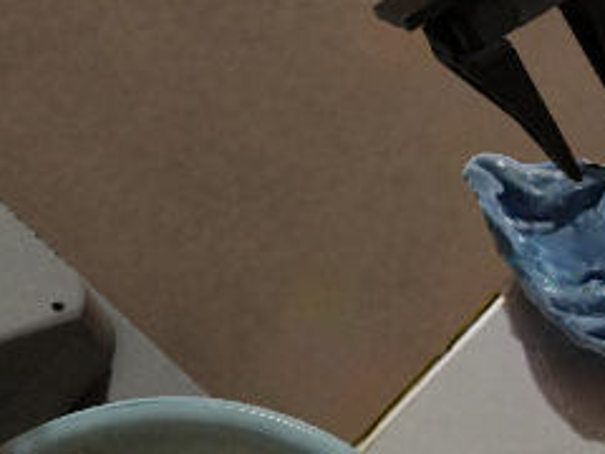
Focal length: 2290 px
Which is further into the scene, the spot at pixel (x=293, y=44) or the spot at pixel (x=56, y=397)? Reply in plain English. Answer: I'd go with the spot at pixel (x=293, y=44).
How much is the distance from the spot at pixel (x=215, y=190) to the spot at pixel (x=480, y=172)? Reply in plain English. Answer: I'd say 95 cm.
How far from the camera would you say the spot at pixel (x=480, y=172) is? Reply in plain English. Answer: Looks like 132 cm.
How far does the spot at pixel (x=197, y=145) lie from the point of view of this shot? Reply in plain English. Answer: Estimated at 227 cm.
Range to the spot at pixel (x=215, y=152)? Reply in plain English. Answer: 226 cm or so.
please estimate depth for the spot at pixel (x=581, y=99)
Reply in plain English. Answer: Around 222 cm.
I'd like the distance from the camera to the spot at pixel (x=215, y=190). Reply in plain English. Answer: I'd estimate 225 cm.
